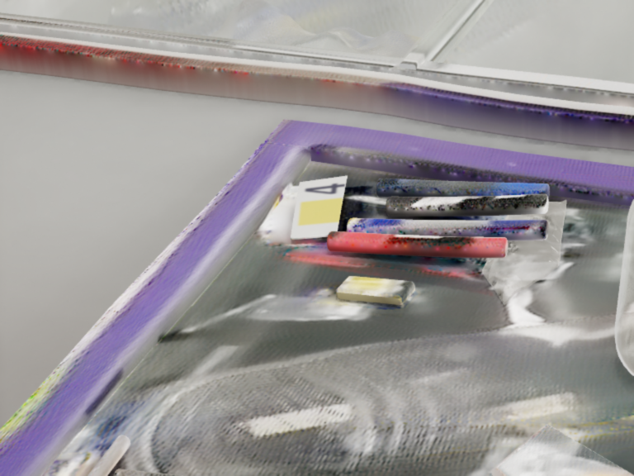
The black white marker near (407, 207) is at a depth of 1.273 m.
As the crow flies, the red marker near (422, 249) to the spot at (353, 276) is 0.063 m.
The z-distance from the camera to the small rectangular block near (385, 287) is 1.177 m.
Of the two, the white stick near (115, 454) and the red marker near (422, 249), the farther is the red marker.
